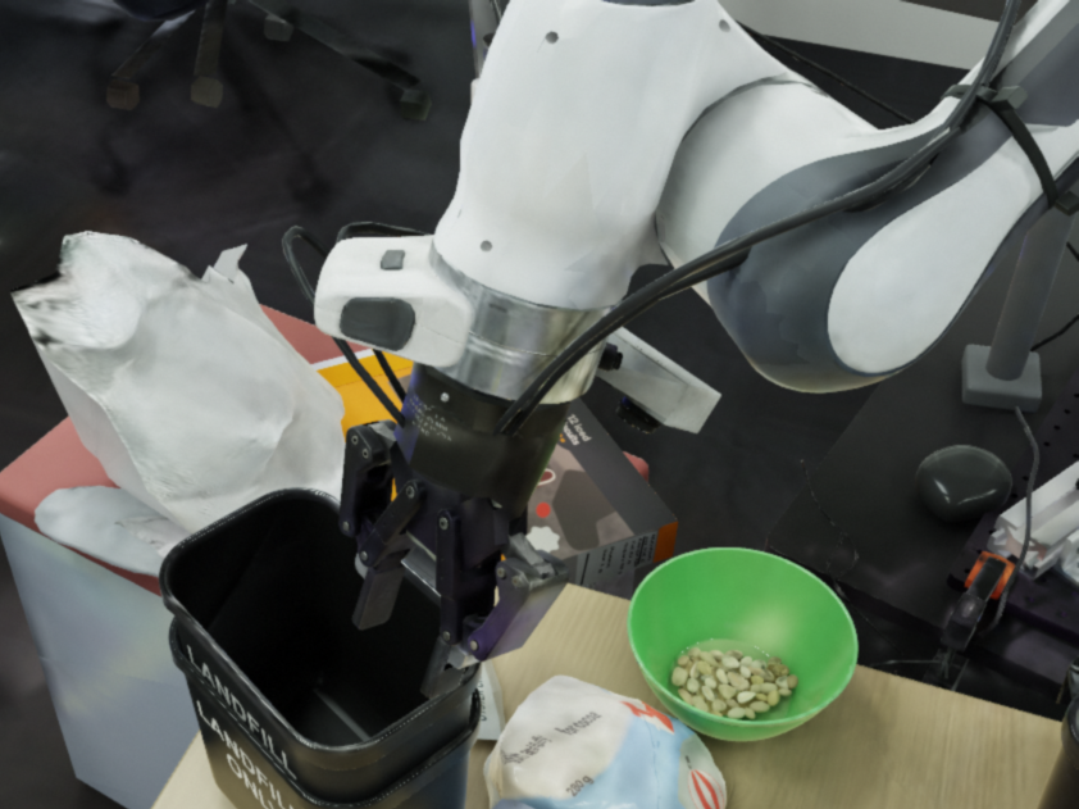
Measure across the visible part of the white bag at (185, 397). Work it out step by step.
Actual span ≈ 24.6 cm
Edge pixels: (66, 410), (329, 382)
Apparent span = √((329 - 66)² + (410 - 382)²) = 264 px
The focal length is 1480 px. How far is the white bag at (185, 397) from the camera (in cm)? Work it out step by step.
Distance = focal length · actual span / apparent span = 1480 · 24.6 / 264 = 137.9 cm
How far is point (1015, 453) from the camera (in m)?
1.278
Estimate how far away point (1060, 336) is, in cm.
138.8
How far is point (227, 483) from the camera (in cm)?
130.4
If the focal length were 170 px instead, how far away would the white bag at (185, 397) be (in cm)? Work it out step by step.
Distance = focal length · actual span / apparent span = 170 · 24.6 / 264 = 15.8 cm
